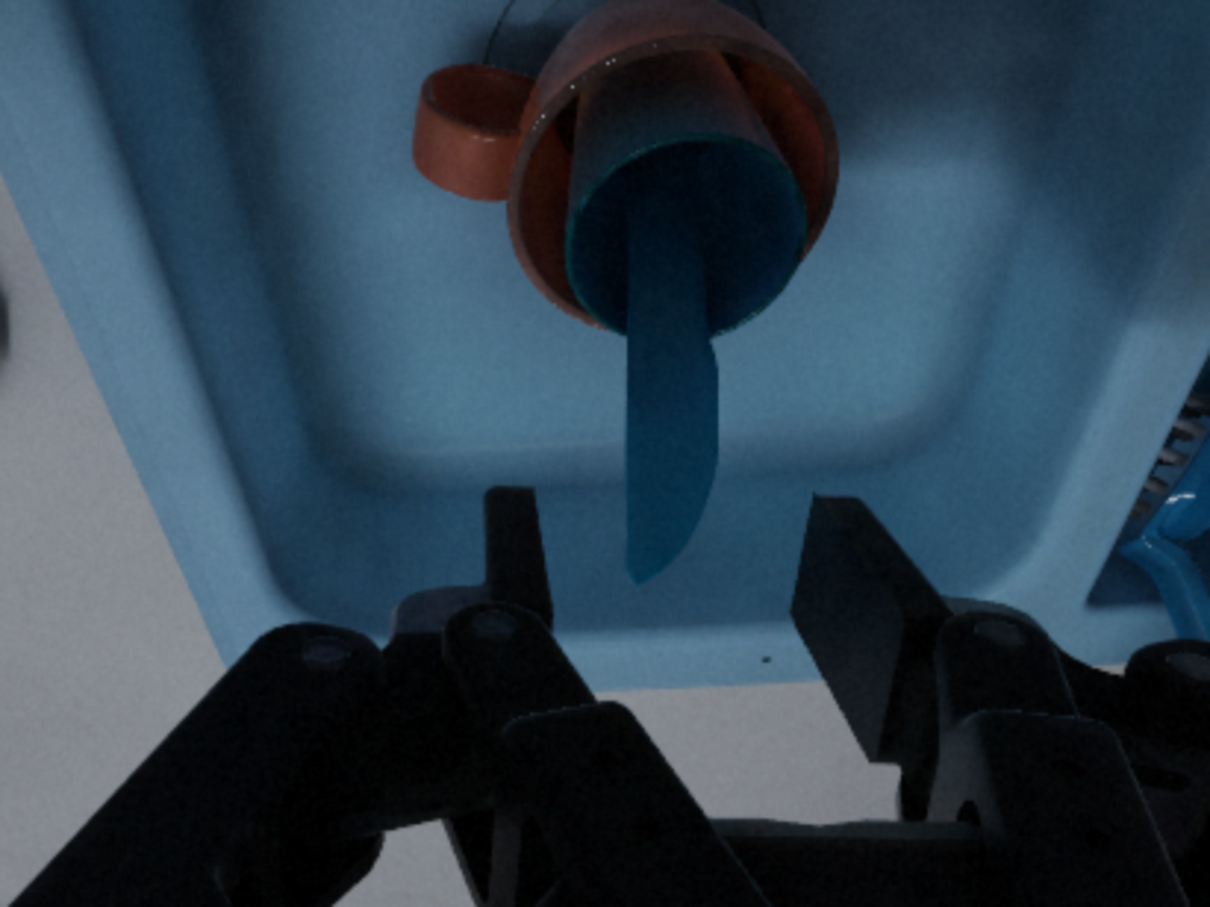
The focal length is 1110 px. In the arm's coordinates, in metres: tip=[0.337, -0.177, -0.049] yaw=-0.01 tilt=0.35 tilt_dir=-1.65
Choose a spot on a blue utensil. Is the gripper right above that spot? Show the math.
Blue utensil: at (684, 440)
Spot straight below the gripper: (637, 340)
Gap right in the image ≈ 0.009 m
Gap up in the image ≈ -0.009 m
Image right, in the arm's axes = (cos(yaw), sin(yaw)) = (cos(-0.01), sin(-0.01)) = (1.000, -0.010)
Image up, in the arm's axes = (-sin(yaw), cos(yaw)) = (0.010, 1.000)
Move = gap right × image right + gap up × image up = 0.009 × (1.000, -0.010) + (-0.009) × (0.010, 1.000) = (0.009, -0.009) m
New position = tip + move = (0.337, -0.177) + (0.009, -0.009) = (0.346, -0.186) m
Distance to move = √(0.009² + (-0.009)²) = 0.013 m
Lined up (within 0.02 m)? 0.013 < 0.02, so yes
